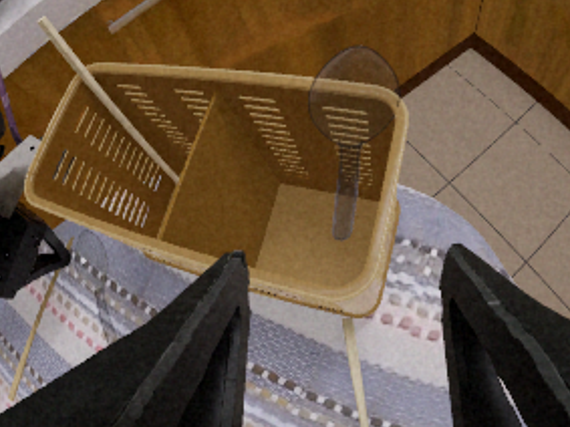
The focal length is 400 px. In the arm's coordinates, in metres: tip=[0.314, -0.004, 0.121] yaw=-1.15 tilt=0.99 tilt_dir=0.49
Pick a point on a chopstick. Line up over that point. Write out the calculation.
Chopstick: at (69, 57)
Where the gripper would land: (356, 287)
Gap right in the picture ≈ -0.159 m
Gap up in the picture ≈ 0.125 m
Picture right, in the arm's axes = (cos(yaw), sin(yaw)) = (cos(-1.15), sin(-1.15)) = (0.408, -0.913)
Picture up, in the arm's axes = (-sin(yaw), cos(yaw)) = (0.913, 0.408)
Move = gap right * picture right + gap up * picture up = -0.159 * (0.408, -0.913) + 0.125 * (0.913, 0.408) = (0.049, 0.196) m
Target = tip + move = (0.314, -0.004) + (0.049, 0.196) = (0.363, 0.192) m
Length of the move = sqrt(0.049^2 + 0.196^2) = 0.202 m
Lined up already (within 0.02 m)? 0.202 >= 0.02, so no
